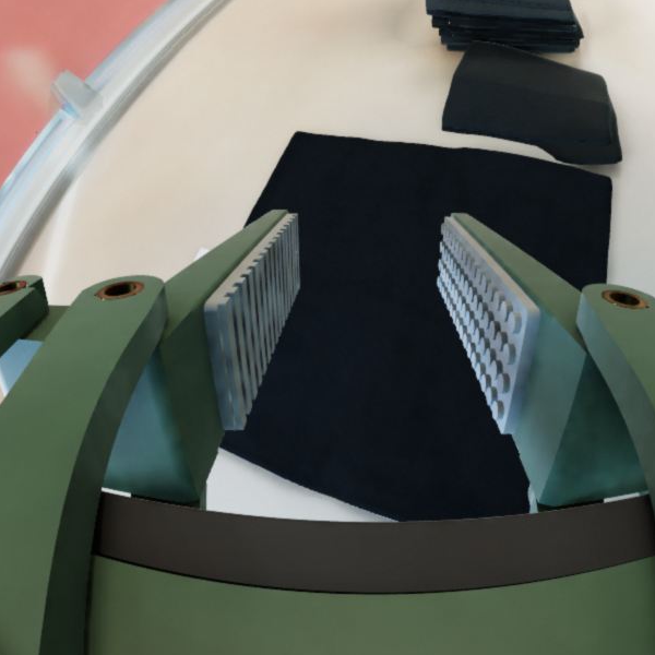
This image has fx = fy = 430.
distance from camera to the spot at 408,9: 19.6 inches
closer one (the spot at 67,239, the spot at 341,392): the spot at 341,392
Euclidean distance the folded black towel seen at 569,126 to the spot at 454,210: 5.9 inches
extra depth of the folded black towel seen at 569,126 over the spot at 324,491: 1.8 inches
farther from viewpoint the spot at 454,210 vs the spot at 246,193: the spot at 246,193
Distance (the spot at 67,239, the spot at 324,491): 18.1 inches
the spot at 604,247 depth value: 11.2 inches
